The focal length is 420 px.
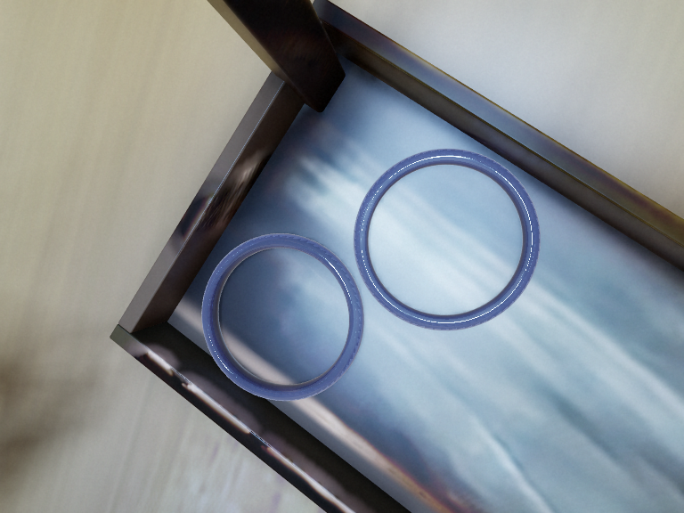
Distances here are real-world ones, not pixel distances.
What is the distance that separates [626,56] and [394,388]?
0.155m

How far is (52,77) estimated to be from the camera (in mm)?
204

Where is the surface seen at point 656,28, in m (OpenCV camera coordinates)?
(0.116, -0.084, 0.156)

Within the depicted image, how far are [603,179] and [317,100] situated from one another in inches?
4.01

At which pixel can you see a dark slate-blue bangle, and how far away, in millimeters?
[531,252], 152 millimeters

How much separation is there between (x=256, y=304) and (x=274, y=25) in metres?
0.110

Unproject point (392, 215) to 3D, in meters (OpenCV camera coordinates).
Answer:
(0.020, -0.017, 0.169)

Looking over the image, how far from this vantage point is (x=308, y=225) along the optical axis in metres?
0.176

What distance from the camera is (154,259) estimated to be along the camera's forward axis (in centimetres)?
19.8

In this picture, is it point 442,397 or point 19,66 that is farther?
point 19,66

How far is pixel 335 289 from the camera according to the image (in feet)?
0.574

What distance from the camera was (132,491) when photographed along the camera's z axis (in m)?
0.206

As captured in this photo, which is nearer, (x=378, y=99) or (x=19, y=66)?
(x=378, y=99)

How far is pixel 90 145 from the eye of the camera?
20.2cm

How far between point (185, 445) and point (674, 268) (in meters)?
0.216

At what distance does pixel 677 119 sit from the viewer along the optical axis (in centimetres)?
15.6

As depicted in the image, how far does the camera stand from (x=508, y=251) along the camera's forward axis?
0.531ft

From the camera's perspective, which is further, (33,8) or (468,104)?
(33,8)
